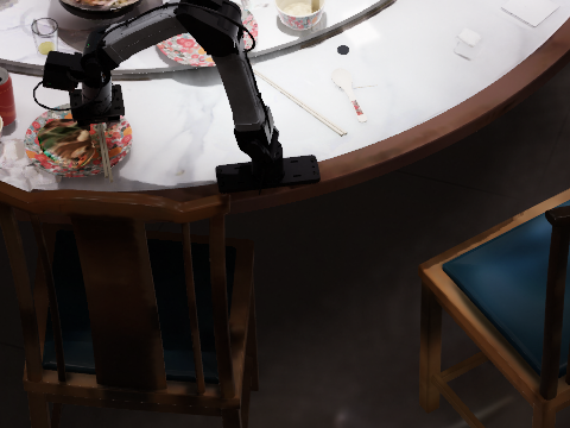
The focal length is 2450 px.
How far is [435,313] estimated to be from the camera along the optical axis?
506.6 cm

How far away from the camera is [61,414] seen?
518.4 cm

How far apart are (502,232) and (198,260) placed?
630 mm

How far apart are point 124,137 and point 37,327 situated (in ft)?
1.384

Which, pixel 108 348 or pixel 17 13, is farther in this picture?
pixel 17 13

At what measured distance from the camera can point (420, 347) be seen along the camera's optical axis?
5.168 m

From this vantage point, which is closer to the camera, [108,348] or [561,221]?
[561,221]

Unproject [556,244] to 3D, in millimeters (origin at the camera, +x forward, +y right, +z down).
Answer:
(4411, 490, 55)

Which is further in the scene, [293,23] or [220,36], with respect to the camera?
[293,23]

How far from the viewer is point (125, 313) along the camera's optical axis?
181.55 inches

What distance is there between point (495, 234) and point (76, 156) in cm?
89.4

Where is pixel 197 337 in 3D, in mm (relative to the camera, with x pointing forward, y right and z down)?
(4659, -166, 234)

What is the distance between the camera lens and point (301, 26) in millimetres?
4998

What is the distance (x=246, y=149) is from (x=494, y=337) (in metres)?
0.645

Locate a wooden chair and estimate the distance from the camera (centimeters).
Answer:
(529, 302), 489.2 centimeters

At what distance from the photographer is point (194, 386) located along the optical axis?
4.792 metres

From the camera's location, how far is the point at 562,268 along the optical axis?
446.4cm

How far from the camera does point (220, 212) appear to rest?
172.70 inches
